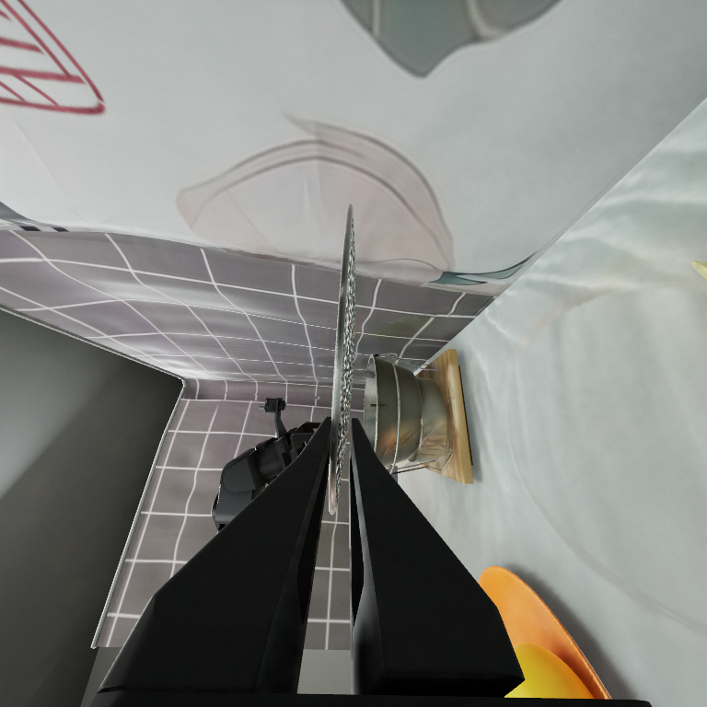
(1) Which is nearer to us in this shot, the metal stove bowl at x=403, y=434 or the round silver wire grill mesh at x=347, y=258? Tell me briefly.
Solution: The round silver wire grill mesh sits closer.
(2) Find the distance between the square brown wooden board at x=461, y=463 and the camera. Tell me briefly.
Solution: It's 32.1 cm away.
(3) Where along the depth axis is point x=342, y=283, counting from the camera? Tell me briefly.
Solution: Roughly 9.9 cm.
(4) distance camera point x=384, y=367
Tell me briefly.
Solution: Point x=384, y=367 sits about 39.1 cm away.
